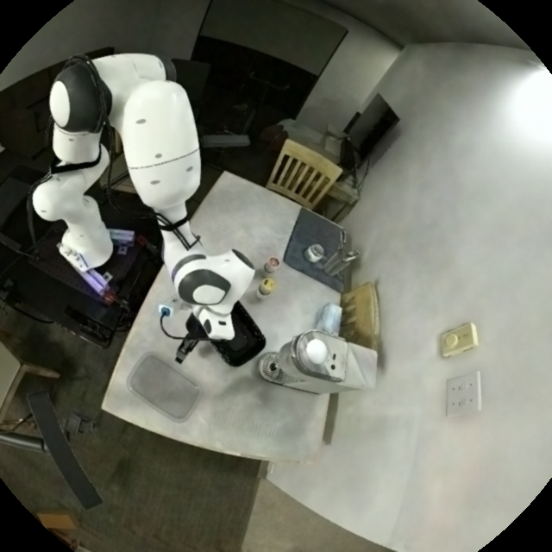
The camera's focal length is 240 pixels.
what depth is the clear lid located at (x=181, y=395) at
61.4cm
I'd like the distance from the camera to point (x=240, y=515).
92.7cm
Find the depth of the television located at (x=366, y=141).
151.2cm
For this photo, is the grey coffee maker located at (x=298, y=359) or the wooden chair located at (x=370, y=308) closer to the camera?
the grey coffee maker
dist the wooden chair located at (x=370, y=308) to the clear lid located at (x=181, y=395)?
79.3cm
